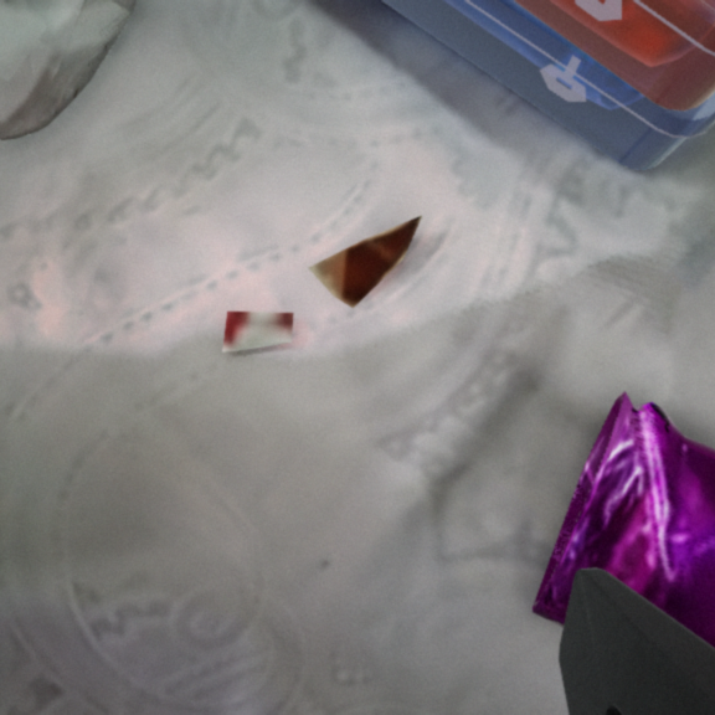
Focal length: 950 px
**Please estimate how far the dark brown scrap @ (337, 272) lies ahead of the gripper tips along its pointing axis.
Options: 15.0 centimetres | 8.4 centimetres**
15.0 centimetres

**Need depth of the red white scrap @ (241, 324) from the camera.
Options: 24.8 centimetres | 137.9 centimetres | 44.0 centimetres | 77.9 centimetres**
24.8 centimetres

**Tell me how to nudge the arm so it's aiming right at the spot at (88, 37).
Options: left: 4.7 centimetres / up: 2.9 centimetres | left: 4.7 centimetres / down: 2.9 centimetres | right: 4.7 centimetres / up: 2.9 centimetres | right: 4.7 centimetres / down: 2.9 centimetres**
left: 4.7 centimetres / up: 2.9 centimetres

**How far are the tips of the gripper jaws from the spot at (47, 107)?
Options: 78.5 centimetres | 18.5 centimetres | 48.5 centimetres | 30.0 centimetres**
18.5 centimetres

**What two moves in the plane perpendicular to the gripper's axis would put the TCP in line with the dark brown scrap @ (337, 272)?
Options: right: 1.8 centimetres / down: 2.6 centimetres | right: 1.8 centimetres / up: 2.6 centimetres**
right: 1.8 centimetres / down: 2.6 centimetres

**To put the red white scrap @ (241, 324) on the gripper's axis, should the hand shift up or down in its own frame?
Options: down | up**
down

